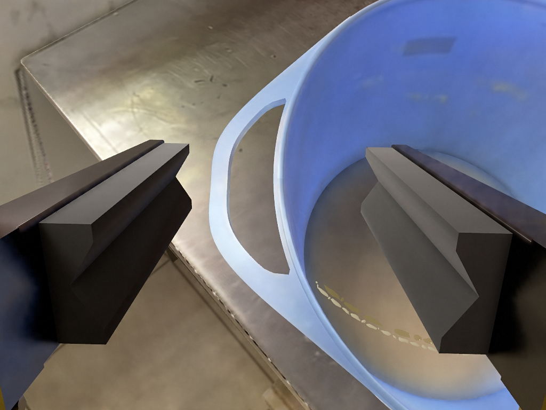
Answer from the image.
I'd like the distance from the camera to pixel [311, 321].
~19.8cm.
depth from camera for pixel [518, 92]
~35.5cm.
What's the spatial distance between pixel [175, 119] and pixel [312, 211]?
~17.8cm.
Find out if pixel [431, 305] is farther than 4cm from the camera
Yes.
